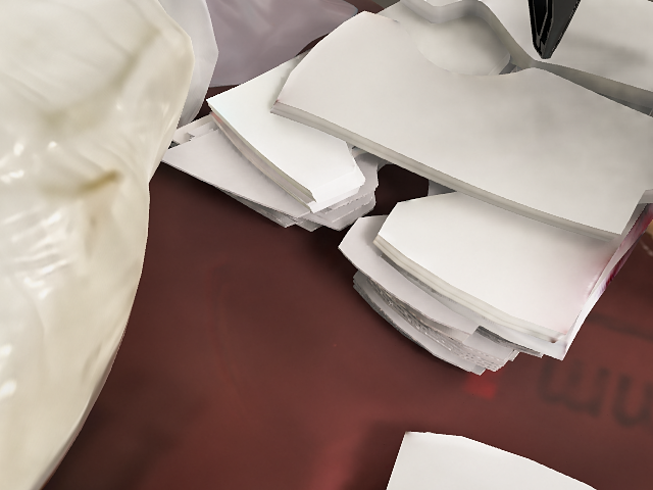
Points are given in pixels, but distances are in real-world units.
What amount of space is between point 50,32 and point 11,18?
17 millimetres

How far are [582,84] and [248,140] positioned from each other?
0.196m

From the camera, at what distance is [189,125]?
547mm

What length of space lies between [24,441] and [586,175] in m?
0.294

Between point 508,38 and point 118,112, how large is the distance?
25.8 centimetres

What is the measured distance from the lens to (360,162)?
50.8 cm

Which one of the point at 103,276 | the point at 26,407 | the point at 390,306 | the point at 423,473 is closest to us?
the point at 26,407

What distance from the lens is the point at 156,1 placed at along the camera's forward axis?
1.443 feet

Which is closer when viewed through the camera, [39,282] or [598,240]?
[39,282]

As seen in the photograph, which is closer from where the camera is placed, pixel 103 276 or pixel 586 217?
pixel 103 276

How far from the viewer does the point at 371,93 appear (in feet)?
1.657

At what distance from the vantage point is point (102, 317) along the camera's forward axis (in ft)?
1.221

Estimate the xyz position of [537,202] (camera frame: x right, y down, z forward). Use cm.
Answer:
(10.3, -2.1, 45.1)

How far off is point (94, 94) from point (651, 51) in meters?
0.328

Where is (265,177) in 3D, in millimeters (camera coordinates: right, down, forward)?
(-33, -37, 496)

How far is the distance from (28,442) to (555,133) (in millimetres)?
303

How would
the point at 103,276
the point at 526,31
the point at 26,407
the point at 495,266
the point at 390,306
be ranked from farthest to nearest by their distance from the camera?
the point at 526,31 → the point at 390,306 → the point at 495,266 → the point at 103,276 → the point at 26,407

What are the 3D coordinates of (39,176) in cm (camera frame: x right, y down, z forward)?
(-11.1, -2.7, 35.6)

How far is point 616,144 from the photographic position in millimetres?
482

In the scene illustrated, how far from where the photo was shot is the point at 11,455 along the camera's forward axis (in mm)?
342

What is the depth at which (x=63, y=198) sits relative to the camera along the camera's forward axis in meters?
0.359

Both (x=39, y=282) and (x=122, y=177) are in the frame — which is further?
(x=122, y=177)

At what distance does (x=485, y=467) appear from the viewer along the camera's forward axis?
0.397 metres
